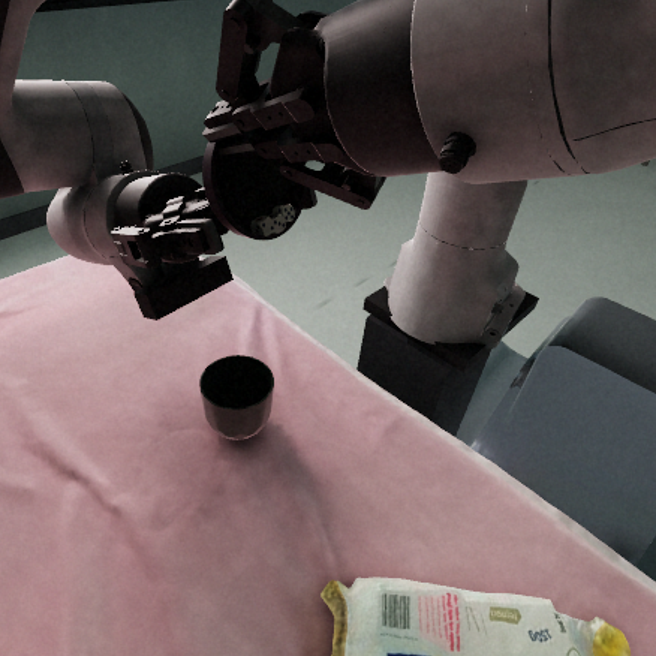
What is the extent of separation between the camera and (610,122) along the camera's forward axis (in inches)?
5.96

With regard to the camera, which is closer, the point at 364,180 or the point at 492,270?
the point at 364,180

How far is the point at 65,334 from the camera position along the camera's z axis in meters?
0.65

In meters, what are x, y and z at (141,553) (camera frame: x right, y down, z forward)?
(-0.165, 0.200, 0.450)

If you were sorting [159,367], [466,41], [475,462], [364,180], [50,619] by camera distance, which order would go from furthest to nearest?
[159,367] > [475,462] > [50,619] > [364,180] > [466,41]

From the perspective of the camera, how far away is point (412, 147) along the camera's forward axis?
202mm

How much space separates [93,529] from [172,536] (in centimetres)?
7.3

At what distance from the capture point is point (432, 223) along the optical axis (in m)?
0.61

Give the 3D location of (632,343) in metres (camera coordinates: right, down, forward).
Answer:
(0.403, 0.021, 0.694)

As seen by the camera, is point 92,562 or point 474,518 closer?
point 92,562

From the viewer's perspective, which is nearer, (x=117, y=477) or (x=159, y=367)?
(x=117, y=477)

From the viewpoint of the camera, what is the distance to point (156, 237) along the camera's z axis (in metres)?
0.34

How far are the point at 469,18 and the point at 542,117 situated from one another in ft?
0.12

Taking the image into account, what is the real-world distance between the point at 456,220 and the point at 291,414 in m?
0.29

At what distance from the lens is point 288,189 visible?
0.38 meters

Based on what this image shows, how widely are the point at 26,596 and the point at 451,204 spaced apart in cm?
55.2

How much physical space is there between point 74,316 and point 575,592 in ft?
2.12

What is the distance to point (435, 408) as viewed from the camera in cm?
71.9

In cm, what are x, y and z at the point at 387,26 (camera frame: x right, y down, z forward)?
(2.1, -11.0, 18.7)

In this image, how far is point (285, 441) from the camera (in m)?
0.56

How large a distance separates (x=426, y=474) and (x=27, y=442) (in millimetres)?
417

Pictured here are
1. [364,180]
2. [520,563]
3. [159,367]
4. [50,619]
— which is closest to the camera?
[364,180]

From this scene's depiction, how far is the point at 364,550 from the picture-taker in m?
0.47
